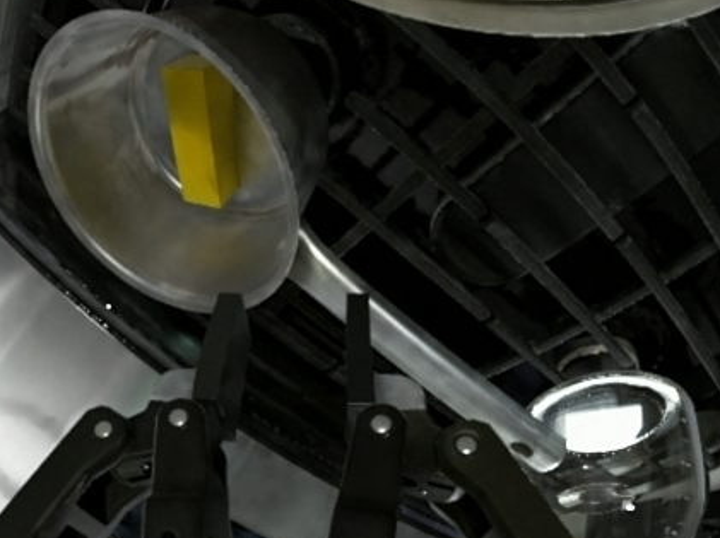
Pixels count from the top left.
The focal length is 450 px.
Q: find the forward offset of the small open steel pot at pixel [253, 243] from the fingertips along the gripper's axis
A: around 10.5 centimeters
Q: Tell me the sideways offset of the small open steel pot at pixel [253, 243] relative to the end effector.
A: 3.5 centimeters left
Q: is the spot at pixel [505, 118] more right than the gripper fingers
(yes/no)
A: yes
Q: How far to go forward till I'm level with the spot at pixel [505, 118]?
A: around 10.3 centimeters
